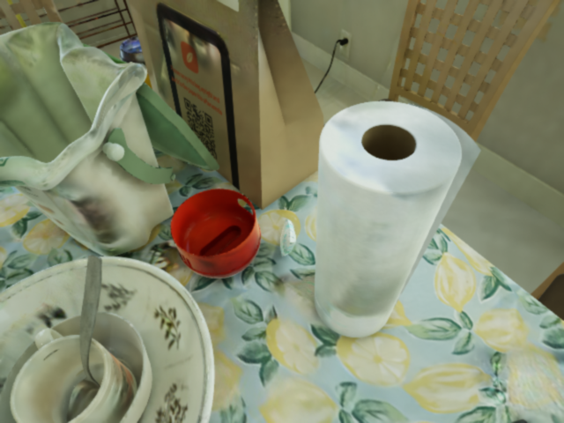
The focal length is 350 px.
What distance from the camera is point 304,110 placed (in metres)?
0.526

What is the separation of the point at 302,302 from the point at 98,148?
317mm

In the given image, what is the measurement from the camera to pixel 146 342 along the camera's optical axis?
0.440 metres

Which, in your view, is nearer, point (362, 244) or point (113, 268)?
point (362, 244)

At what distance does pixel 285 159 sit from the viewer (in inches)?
22.26

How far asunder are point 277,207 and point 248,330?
209 mm

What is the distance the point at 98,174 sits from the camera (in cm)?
41.0

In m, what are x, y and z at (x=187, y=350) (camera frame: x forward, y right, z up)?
(0.409, -0.111, -0.162)

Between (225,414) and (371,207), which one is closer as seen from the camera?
(371,207)

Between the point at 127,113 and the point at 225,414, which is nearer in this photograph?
the point at 225,414

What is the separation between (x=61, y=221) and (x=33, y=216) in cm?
18.5

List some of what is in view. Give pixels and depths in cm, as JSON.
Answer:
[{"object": "silver spoon", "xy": [91, 291], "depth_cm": 32.9}, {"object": "compost bin", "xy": [85, 152], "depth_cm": 36.6}, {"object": "chair", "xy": [487, 100], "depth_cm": 97.8}, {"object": "red round container", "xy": [204, 248], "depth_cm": 52.4}]

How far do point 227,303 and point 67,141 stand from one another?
0.384m

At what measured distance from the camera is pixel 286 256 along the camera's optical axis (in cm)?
52.4

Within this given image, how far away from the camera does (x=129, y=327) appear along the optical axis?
392 mm

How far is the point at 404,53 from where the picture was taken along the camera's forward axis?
1125 millimetres

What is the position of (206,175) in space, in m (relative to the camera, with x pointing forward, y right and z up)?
(0.642, -0.139, 0.066)

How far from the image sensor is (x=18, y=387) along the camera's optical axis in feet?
1.042
